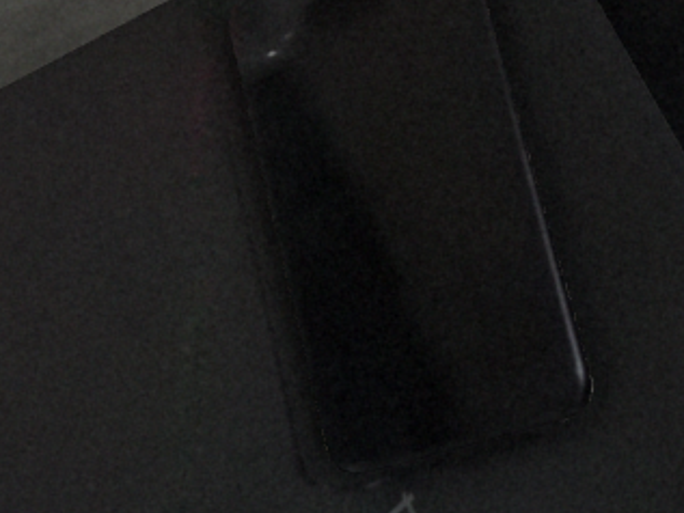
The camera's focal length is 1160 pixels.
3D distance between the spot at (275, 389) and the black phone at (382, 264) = 2 inches
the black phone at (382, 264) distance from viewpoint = 13 inches
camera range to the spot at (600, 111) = 13 inches
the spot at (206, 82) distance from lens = 14 inches
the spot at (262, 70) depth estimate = 14 inches
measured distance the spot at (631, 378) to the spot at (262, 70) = 5 inches
